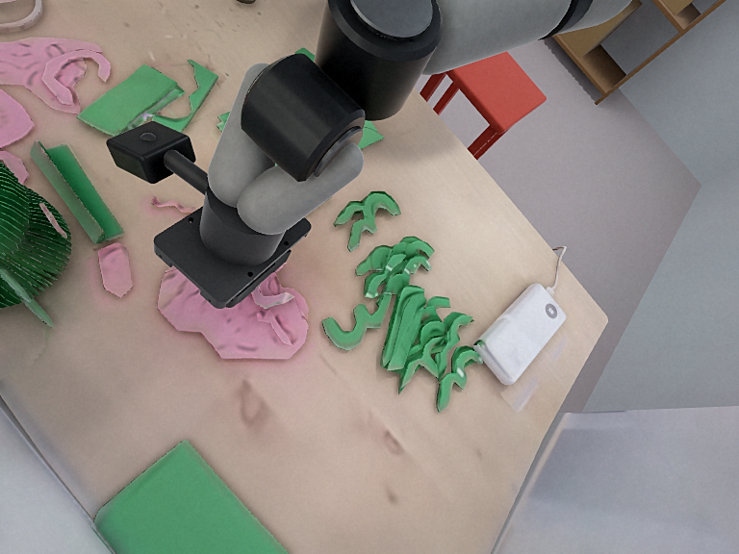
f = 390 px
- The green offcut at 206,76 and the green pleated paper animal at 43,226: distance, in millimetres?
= 268
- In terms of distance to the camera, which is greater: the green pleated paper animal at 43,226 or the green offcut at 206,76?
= green offcut
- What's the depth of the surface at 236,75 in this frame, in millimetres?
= 496
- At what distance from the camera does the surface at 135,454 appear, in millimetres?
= 325
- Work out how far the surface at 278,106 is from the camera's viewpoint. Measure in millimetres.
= 202
